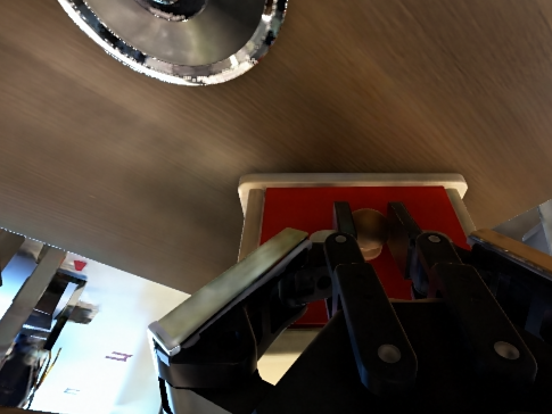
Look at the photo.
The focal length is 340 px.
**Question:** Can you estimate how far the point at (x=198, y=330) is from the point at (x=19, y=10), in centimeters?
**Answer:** Estimated: 16.5 centimeters.

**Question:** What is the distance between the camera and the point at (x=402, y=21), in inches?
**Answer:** Close to 5.5 inches.

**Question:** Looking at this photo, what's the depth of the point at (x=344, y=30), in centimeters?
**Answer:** The depth is 14.6 centimeters.

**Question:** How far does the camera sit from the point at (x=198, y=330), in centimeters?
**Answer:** I'd say 8.4 centimeters.

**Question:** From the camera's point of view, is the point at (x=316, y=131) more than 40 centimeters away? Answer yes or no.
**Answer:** No.

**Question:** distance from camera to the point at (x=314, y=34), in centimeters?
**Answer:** It's 14.9 centimeters away.

